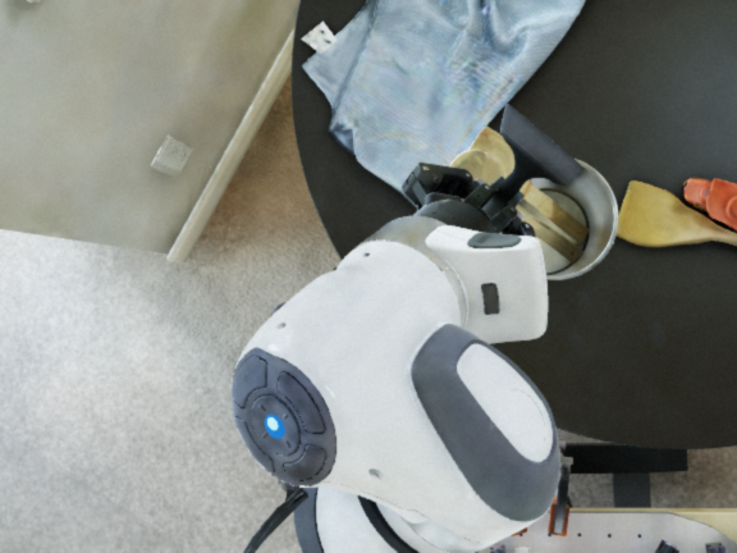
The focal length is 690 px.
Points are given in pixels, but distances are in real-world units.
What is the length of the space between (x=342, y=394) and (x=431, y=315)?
89mm

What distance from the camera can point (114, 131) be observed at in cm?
131.4

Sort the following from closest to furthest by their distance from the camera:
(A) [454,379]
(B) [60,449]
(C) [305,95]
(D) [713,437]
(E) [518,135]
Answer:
1. (A) [454,379]
2. (E) [518,135]
3. (D) [713,437]
4. (C) [305,95]
5. (B) [60,449]

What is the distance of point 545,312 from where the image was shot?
42.1cm

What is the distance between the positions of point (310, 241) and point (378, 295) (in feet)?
4.700

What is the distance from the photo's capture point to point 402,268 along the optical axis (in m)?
0.396

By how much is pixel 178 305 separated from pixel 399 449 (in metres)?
1.595

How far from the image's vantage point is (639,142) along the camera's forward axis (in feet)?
3.023

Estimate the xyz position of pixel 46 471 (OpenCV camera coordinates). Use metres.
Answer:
(-0.852, 0.519, 1.890)

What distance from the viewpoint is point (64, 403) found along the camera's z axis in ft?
6.196

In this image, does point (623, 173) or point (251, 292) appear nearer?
point (623, 173)

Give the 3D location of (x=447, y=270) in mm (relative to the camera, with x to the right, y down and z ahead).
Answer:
(47, -3, 410)

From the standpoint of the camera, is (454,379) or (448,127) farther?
(448,127)

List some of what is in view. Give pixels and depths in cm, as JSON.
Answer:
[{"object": "wooden utensil", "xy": [644, 213], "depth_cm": 91.0}]

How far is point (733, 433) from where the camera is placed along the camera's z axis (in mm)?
883

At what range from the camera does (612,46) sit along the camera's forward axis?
93.4 centimetres

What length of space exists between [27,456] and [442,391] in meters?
1.873

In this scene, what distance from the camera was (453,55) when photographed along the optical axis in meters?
0.950
